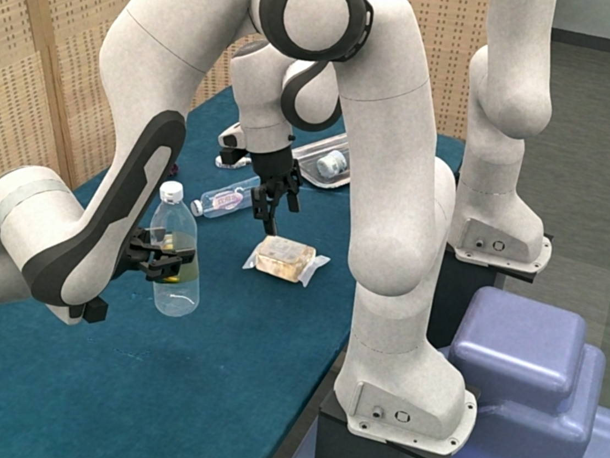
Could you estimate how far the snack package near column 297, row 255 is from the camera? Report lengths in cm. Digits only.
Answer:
141
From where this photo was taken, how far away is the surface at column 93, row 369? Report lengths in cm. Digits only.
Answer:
120
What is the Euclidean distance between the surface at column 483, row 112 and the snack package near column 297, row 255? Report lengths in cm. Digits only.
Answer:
44
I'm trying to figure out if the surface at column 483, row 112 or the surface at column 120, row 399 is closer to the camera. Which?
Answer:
surface at column 120, row 399
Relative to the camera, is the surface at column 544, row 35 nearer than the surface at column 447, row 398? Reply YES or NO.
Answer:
NO
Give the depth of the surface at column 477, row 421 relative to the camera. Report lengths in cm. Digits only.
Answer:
127
